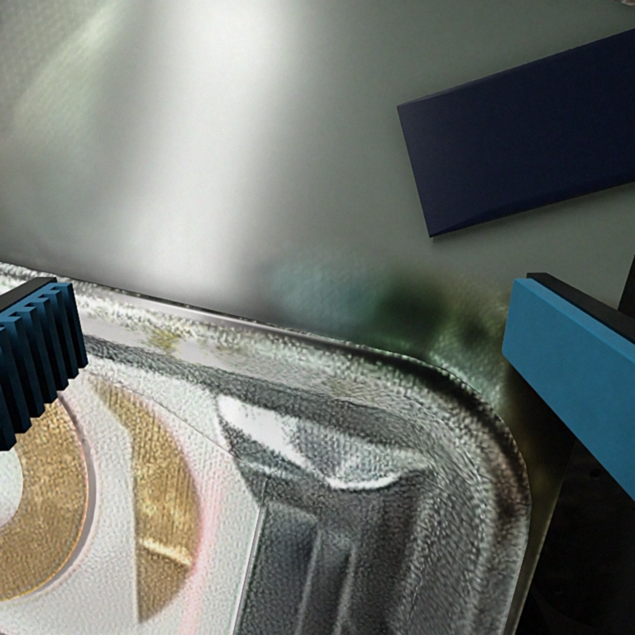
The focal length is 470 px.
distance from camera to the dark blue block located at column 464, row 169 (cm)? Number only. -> 12.0
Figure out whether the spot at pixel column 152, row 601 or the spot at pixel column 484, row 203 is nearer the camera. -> spot at pixel column 484, row 203
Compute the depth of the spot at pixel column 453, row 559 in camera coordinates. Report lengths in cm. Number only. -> 12.0
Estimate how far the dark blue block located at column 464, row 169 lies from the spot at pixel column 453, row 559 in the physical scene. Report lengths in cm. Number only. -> 10.0
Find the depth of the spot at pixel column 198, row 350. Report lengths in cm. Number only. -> 12.4
